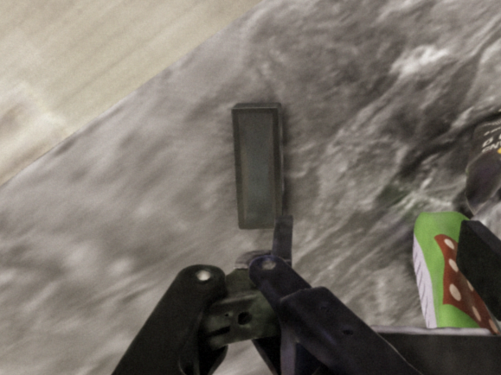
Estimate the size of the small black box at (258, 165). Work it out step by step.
True size ~ 12.2 cm
Edge pixels: (256, 102), (260, 228)
Size in the image = sqrt((260 - 256)**2 + (228 - 102)**2) = 126 px
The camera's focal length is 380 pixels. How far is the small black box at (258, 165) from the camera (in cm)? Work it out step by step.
Distance from the camera = focal length * true size / size in the image = 380 * 12.2 / 126 = 36.8 cm
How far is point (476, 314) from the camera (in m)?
0.276
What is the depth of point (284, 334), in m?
0.095
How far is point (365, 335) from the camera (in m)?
0.080
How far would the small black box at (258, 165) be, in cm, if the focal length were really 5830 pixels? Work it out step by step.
Distance from the camera = focal length * true size / size in the image = 5830 * 12.2 / 126 = 564.5 cm
